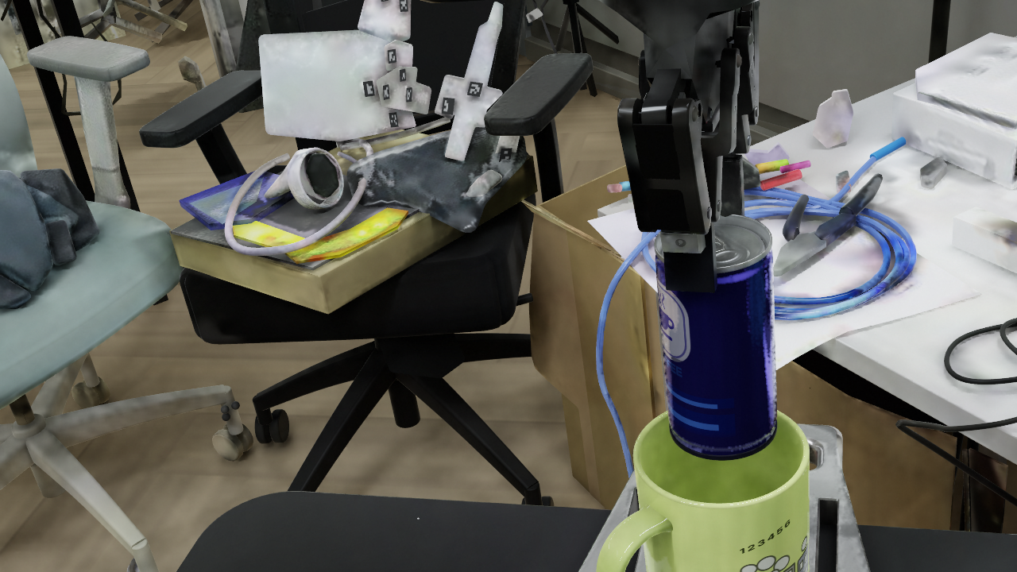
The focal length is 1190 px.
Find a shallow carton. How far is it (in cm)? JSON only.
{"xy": [346, 247], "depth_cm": 160.1}
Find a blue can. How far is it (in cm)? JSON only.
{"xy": [741, 407], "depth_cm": 54.3}
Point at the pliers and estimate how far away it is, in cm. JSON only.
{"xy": [827, 230], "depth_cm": 104.5}
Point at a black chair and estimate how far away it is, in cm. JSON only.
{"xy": [419, 360], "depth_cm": 179.1}
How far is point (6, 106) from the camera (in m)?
2.051
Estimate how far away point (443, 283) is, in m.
1.668
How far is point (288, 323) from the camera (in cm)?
173.3
